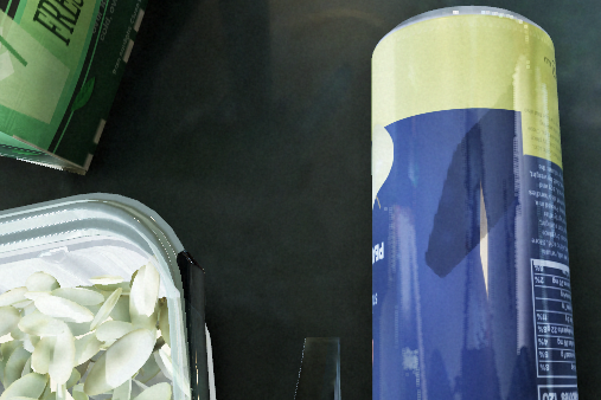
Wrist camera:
**Fingertips to the seed at (132, 349): how far?
1. 5.2 cm
2. 24.8 cm
3. 11.3 cm**
3

**Is the point at (42, 283) less than 31 cm from the gripper's fingertips?
1. No
2. Yes**
2

